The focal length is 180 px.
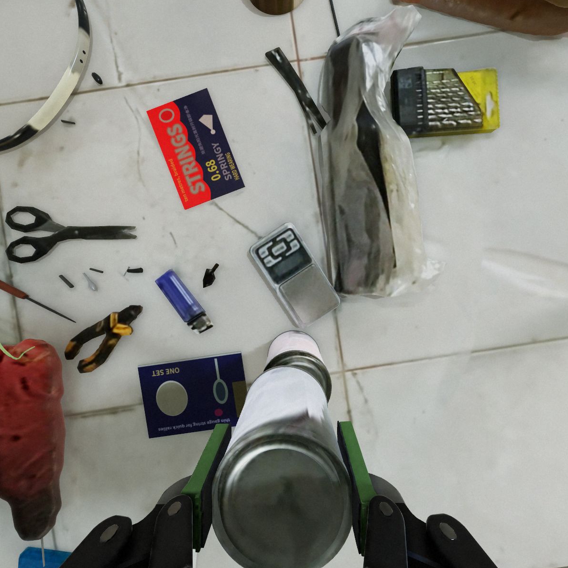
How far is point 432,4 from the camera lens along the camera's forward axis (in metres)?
0.210

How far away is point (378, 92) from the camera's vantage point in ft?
0.664

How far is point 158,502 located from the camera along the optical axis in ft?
0.265

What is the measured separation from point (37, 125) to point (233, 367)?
14.86 inches

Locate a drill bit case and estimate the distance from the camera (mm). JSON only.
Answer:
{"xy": [424, 110], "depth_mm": 208}

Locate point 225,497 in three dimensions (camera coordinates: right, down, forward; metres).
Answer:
(-0.026, 0.096, 0.087)

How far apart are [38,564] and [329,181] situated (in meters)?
0.592

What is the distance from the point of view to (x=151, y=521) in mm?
75

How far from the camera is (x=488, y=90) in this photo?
0.687ft

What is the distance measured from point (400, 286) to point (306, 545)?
20.6cm

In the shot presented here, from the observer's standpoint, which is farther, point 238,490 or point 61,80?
point 61,80

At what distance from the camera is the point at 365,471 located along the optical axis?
86 mm

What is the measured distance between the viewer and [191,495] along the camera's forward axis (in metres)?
0.079

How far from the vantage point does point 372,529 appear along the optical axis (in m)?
0.065

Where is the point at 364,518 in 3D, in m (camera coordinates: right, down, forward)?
(0.032, 0.092, 0.074)

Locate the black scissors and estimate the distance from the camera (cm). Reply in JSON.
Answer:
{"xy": [75, 233], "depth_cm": 23.5}

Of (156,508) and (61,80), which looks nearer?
(156,508)

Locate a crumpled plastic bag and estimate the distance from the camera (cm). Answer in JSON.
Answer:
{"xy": [379, 266], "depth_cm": 19.9}

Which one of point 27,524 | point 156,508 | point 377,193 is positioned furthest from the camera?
point 27,524

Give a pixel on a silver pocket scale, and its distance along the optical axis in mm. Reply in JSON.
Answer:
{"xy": [283, 263], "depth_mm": 217}

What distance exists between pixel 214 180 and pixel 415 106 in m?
0.257
